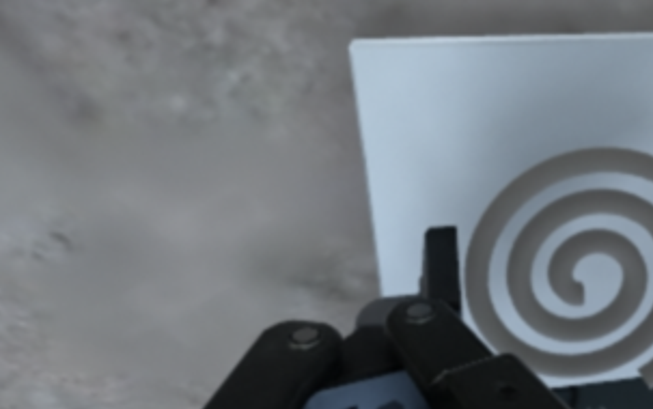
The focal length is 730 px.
(1) Depth reading at the grey mosquito coil seen at [524, 298] in centimetres? Number only.
Solution: 15.5
(2) Please determine whether point [429, 382] is closer to the camera than point [449, 293].
Solution: yep
(3) 30 cm: is point [615, 375] farther than that from the camera?
Solution: nope
(4) Report the depth value at point [302, 336]. Measure in centimetres. Number only.
Solution: 11.8
(5) What is the true 3D distance from point [302, 336] to the grey mosquito coil seen at [524, 298] in centimetres? Number only.
Solution: 5.9
(6) Please estimate how far point [388, 179] lies from point [615, 375]. Measure in centimetres. Number only.
Solution: 7.6
